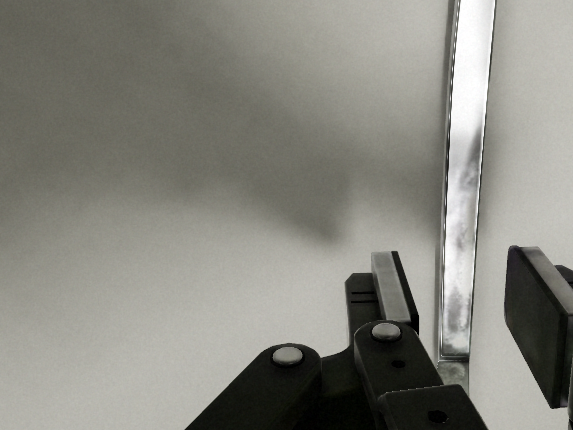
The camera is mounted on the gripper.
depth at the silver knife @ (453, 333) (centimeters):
19.7
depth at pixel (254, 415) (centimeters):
10.0
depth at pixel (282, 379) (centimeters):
10.8
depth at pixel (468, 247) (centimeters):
18.7
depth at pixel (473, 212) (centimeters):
18.3
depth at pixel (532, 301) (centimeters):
14.1
